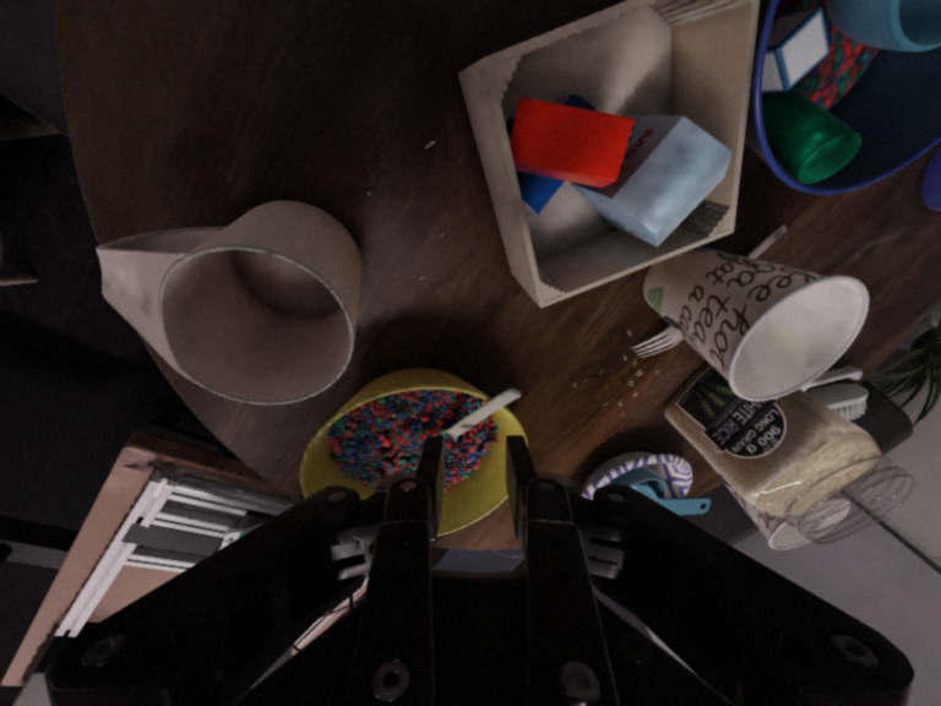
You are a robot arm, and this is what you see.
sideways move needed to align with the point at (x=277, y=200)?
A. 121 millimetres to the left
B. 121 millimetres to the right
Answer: A. 121 millimetres to the left
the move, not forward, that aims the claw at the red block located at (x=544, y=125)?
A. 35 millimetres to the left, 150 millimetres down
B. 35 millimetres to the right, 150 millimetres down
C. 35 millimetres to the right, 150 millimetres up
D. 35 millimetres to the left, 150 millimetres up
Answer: C. 35 millimetres to the right, 150 millimetres up
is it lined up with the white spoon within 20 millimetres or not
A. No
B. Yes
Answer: A. No
